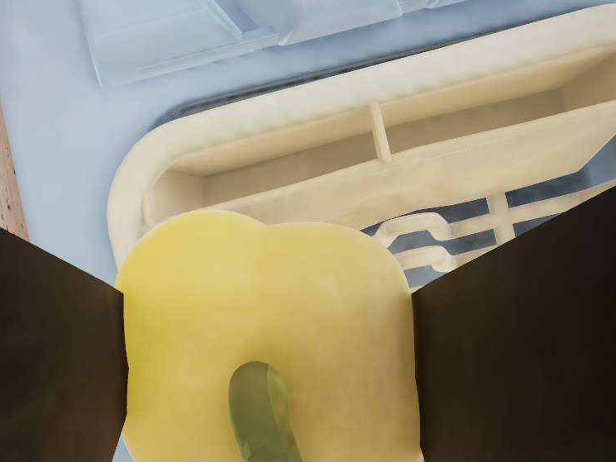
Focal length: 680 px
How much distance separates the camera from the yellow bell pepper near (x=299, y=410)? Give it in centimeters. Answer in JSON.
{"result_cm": 9}
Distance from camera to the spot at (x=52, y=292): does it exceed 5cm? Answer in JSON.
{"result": true}
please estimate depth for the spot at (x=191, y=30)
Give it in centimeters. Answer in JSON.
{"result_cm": 14}
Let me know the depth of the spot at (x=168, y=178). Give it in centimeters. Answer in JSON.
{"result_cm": 17}
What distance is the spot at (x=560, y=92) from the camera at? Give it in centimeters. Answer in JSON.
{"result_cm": 18}
